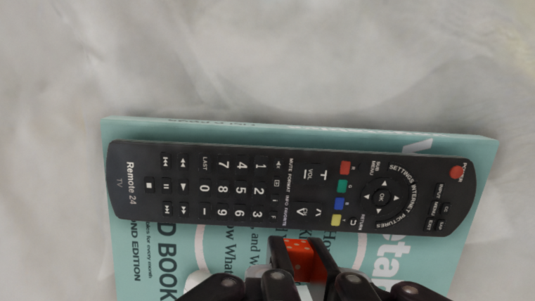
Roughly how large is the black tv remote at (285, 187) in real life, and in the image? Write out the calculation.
Physical size ≈ 21.4 cm
Opposite edges: (106, 178), (474, 197)
Size in pixels = √((474 − 106)² + (197 − 178)²) = 368 px
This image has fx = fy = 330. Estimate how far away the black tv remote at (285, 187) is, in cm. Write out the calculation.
Depth = focal length × physical size ÷ size in pixels = 330 × 21.4 ÷ 368 = 19.2 cm
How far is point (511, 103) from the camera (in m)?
0.20
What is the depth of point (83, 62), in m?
0.22
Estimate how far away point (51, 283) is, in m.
0.26
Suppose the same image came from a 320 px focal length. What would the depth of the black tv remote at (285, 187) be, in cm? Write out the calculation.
Depth = focal length × physical size ÷ size in pixels = 320 × 21.4 ÷ 368 = 18.6 cm
